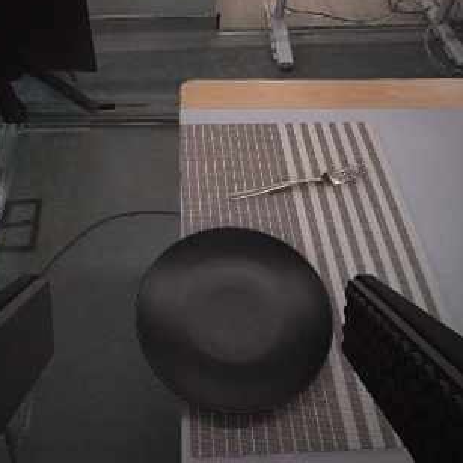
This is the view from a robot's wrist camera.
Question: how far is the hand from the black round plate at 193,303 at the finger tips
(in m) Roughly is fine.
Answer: 0.36 m

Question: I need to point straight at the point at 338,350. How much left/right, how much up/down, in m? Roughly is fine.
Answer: 0.15 m to the right, 0.18 m down

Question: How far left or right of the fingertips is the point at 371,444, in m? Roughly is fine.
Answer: 0.16 m to the right

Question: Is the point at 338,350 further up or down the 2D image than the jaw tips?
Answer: down

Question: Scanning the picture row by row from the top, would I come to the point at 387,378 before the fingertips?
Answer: no

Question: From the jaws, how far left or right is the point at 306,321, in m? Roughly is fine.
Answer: 0.11 m to the right

